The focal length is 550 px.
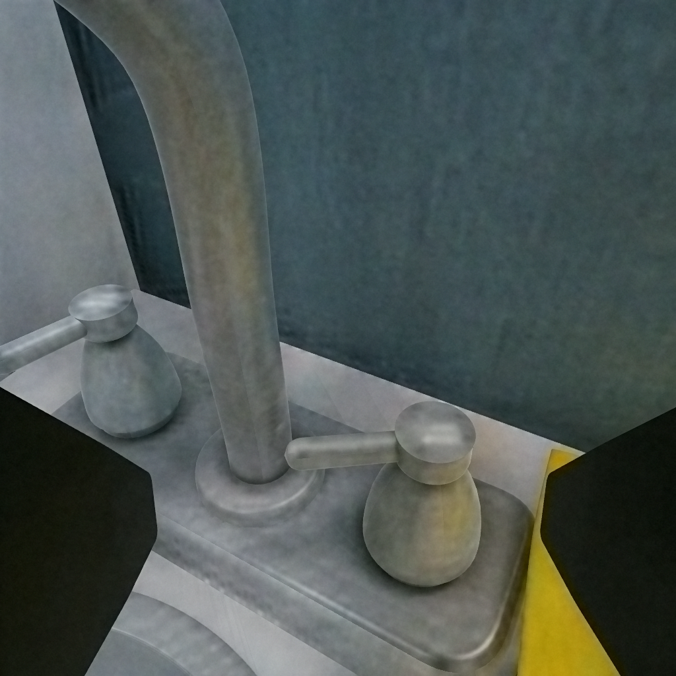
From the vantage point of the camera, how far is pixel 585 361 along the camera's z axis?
6.58 inches

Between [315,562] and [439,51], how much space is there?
0.132 metres

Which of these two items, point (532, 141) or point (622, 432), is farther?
point (622, 432)

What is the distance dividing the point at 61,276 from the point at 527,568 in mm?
200

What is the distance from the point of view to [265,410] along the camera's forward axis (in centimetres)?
13.5

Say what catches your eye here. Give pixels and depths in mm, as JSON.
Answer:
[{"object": "tap handle", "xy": [408, 535], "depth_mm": 123}, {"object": "spout", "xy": [225, 226], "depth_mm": 102}]

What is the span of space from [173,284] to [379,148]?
128 millimetres

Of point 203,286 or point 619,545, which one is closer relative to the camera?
point 619,545

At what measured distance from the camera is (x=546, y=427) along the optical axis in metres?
0.190

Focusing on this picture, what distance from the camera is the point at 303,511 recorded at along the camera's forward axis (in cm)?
15.3

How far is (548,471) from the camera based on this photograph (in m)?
0.144

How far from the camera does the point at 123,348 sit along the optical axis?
158 millimetres

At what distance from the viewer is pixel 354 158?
16.6cm

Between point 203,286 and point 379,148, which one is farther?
point 379,148

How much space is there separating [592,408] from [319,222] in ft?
0.351

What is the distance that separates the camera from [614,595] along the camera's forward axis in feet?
0.216

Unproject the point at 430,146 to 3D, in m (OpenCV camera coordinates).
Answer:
(0.026, -0.053, 0.152)

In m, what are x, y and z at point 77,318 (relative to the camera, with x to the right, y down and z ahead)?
(-0.070, -0.005, 0.149)
